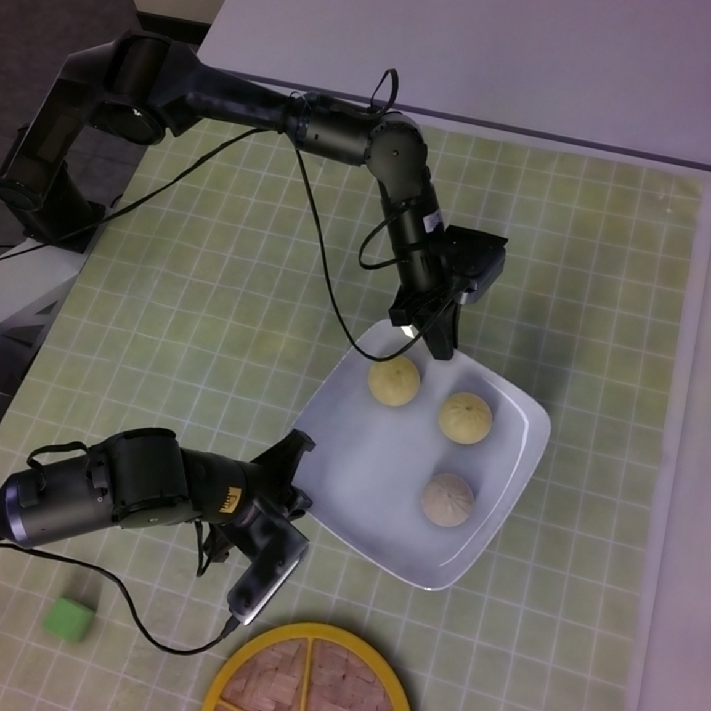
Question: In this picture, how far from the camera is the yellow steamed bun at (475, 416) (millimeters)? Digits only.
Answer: 743

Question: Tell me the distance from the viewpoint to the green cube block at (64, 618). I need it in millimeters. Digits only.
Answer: 781

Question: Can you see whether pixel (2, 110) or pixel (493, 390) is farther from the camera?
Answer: pixel (2, 110)

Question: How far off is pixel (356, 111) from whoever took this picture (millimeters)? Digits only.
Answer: 657

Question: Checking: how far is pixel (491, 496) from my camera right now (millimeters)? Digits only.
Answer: 748

